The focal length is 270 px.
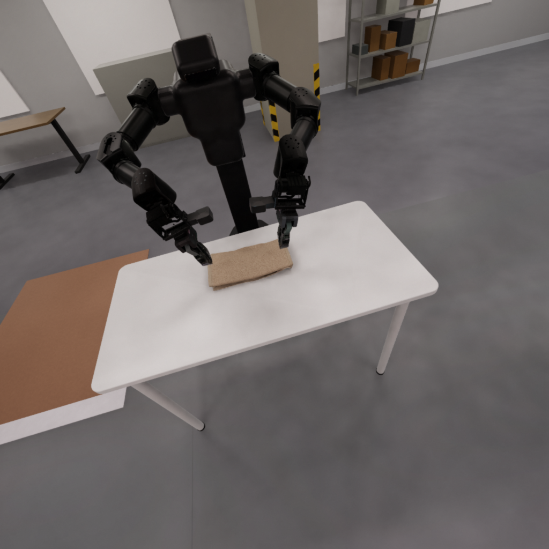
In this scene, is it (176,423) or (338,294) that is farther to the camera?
(176,423)

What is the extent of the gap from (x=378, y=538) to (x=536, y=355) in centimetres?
123.3

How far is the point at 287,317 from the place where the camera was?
0.91 metres

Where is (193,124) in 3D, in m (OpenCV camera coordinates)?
(-0.333, -0.618, 1.096)

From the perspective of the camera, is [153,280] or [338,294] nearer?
[338,294]

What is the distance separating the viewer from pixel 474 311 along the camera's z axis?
1.66 m

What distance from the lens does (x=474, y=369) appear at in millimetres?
1439

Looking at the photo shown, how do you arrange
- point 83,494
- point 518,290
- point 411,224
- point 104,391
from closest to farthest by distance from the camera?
point 104,391 < point 83,494 < point 518,290 < point 411,224

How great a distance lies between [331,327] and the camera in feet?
5.69

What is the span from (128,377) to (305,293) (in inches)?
25.52

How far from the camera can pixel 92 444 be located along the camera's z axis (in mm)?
1475

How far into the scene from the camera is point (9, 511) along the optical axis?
52.21 inches

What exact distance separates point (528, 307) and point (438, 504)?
1262mm

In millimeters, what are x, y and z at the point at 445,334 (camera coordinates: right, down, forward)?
(1021, 361, 1589)

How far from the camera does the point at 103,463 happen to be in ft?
4.61

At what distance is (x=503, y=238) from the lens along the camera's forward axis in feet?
6.60

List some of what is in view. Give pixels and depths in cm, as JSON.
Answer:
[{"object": "brown towel", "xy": [247, 269], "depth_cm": 105.1}]

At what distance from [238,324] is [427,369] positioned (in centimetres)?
117.5
